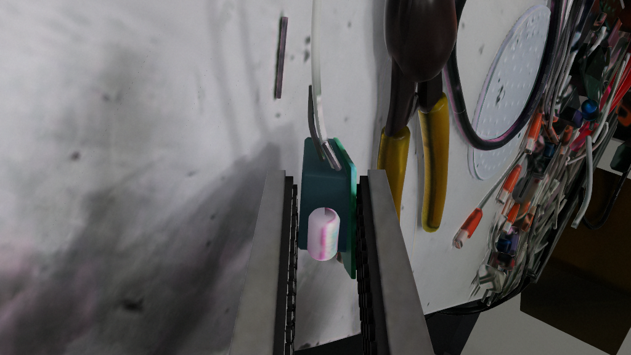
### So how far is the green board at column 333, row 228 from the orange cable connector at column 478, row 215?
1) 392 mm
2) 231 mm
2

### What's the depth of the green board at column 333, row 228 in this frame?
1) 73 mm
2) 130 mm
2

### Which lies at a shorter distance from the camera: the surface at column 532, row 291 or the orange cable connector at column 478, row 215?
1) the surface at column 532, row 291
2) the orange cable connector at column 478, row 215
2

### Depth check: which is nearer the camera, the pale perforated plate at column 498, row 91 or the surface at column 364, row 344?
1) the pale perforated plate at column 498, row 91
2) the surface at column 364, row 344
2

### Estimate, in the real 3D scene, the distance from the yellow handled cable cutters at column 427, row 34 to the pale perforated plate at column 498, row 91.
1) 64 mm
2) 137 mm
2

